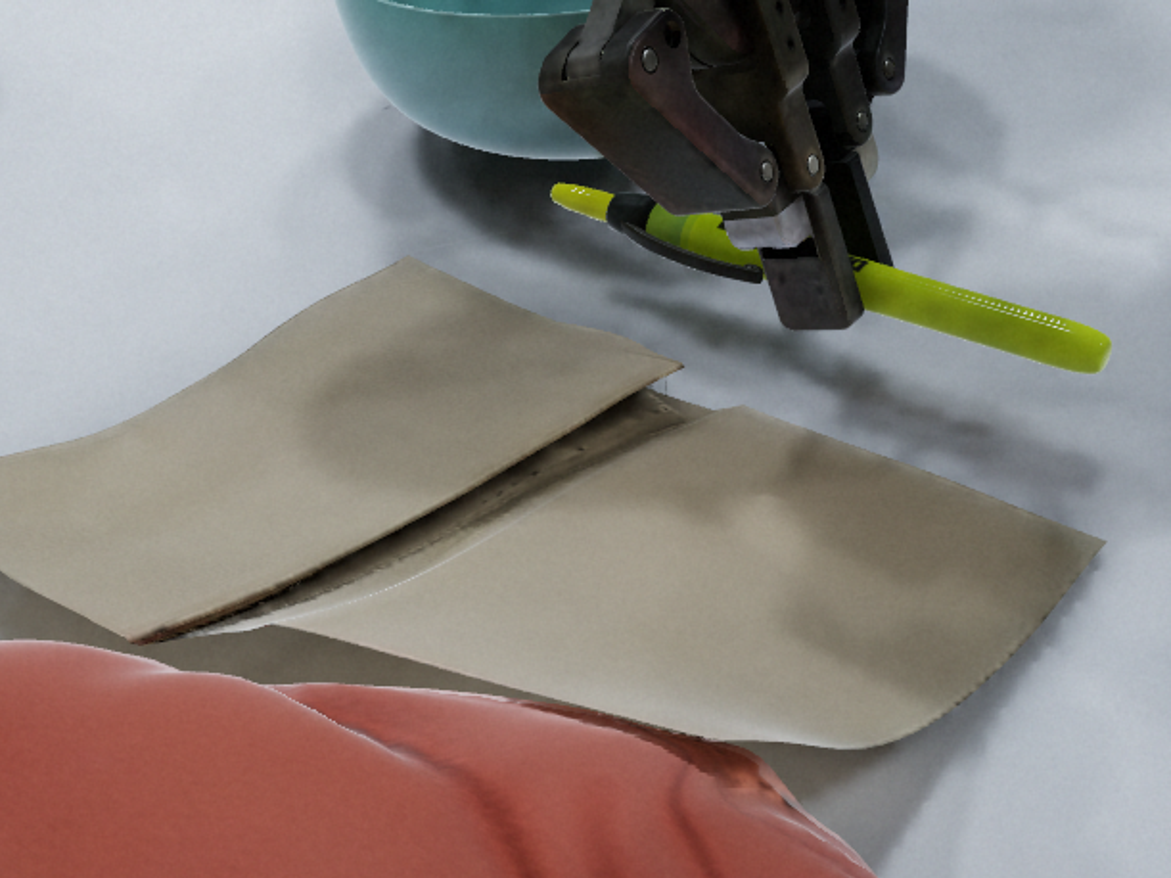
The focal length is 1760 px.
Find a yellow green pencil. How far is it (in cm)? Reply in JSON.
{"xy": [966, 324], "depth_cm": 42.2}
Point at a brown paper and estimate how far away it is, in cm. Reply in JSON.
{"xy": [413, 418], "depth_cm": 42.8}
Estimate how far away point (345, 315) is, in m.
0.478
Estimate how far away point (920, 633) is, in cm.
36.4
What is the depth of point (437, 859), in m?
0.226
